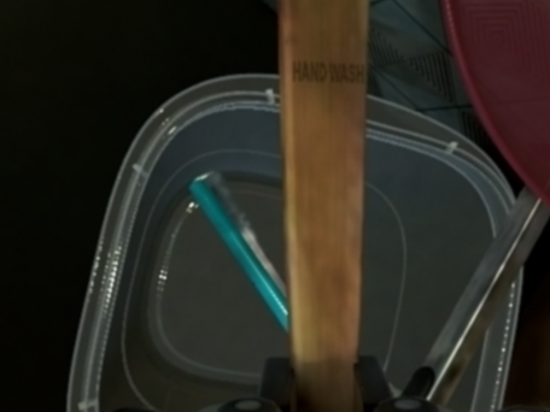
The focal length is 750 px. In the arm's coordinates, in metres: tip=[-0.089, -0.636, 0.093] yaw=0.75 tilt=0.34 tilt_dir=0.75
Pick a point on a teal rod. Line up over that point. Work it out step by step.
Teal rod: at (252, 266)
Going straight down, the gripper lands at: (187, 287)
Gap right in the image ≈ 0.021 m
Gap up in the image ≈ 0.012 m
Image right, in the arm's axes = (cos(yaw), sin(yaw)) = (cos(0.75), sin(0.75)) = (0.732, 0.682)
Image up, in the arm's axes = (-sin(yaw), cos(yaw)) = (-0.682, 0.732)
Move = gap right * image right + gap up * image up = 0.021 * (0.732, 0.682) + 0.012 * (-0.682, 0.732) = (0.007, 0.023) m
Goal = tip + move = (-0.089, -0.636) + (0.007, 0.023) = (-0.082, -0.613) m
Length of the move = sqrt(0.007^2 + 0.023^2) = 0.024 m
Lined up before the move (within 0.02 m)? 0.024 >= 0.02, so no
